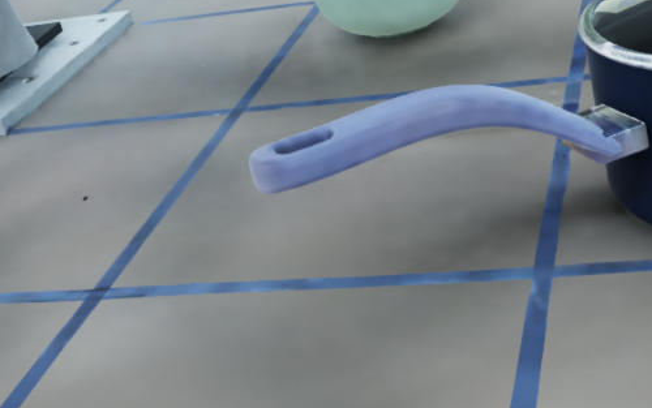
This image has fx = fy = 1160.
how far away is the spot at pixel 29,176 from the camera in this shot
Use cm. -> 80.3
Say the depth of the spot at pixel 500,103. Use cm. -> 50.6
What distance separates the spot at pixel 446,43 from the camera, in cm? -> 86.6
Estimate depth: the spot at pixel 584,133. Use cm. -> 51.7
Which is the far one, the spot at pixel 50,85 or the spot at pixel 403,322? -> spot at pixel 50,85
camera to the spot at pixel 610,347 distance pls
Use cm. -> 49.1
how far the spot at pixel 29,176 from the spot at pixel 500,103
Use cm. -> 40.9
